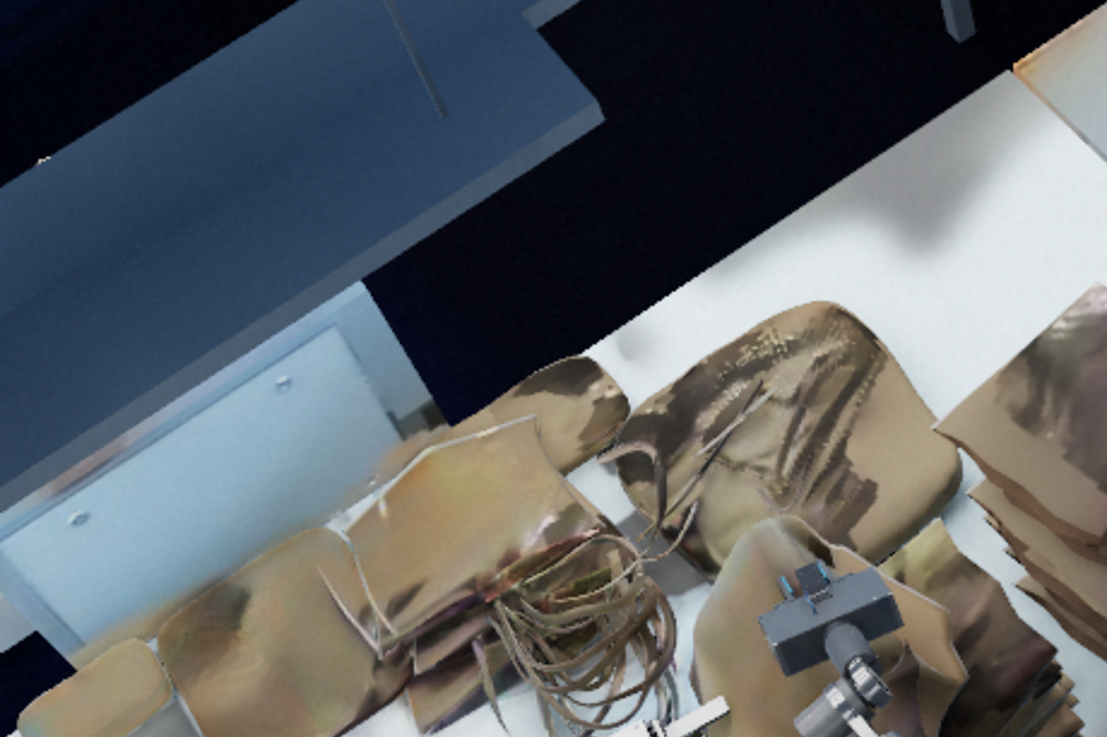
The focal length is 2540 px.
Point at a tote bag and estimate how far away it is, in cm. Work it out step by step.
Pixel: (480, 523)
Edges: (363, 584), (553, 465)
Span in pixels = √((553 − 363)² + (584 − 465)²) = 224 px
Physical span ≈ 32.1 cm
Distance = focal length × physical span / span in pixels = 2540 × 32.1 / 224 = 364.0 cm
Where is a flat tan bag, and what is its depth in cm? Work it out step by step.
Pixel: (299, 632)
Edges: (194, 717), (370, 600)
Span in pixels = √((370 − 194)² + (717 − 600)²) = 211 px
Physical span ≈ 29.6 cm
Distance = focal length × physical span / span in pixels = 2540 × 29.6 / 211 = 356.3 cm
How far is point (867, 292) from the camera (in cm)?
380.3
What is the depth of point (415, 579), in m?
3.62
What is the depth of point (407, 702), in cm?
358.5
